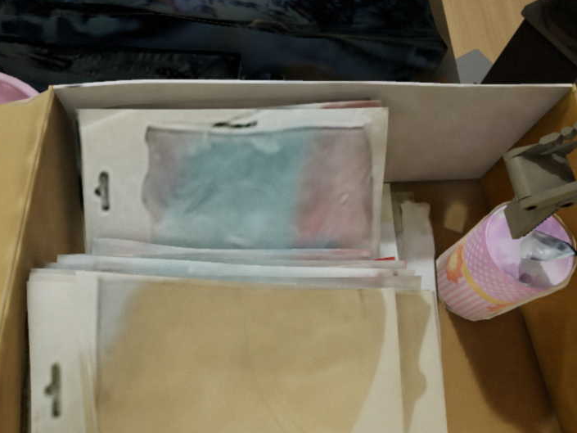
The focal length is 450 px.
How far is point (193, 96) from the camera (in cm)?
32.9
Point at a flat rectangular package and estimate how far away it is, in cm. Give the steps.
Location: (316, 367)
Edge pixels: (253, 366), (400, 363)
Apparent size = sqrt((400 - 253)**2 + (366 - 363)**2) = 147 px
Actual size ~ 8.8 cm
Distance = focal length * actual size / apparent size = 450 * 8.8 / 147 = 26.9 cm
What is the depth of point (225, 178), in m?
0.331
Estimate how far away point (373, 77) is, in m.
0.521
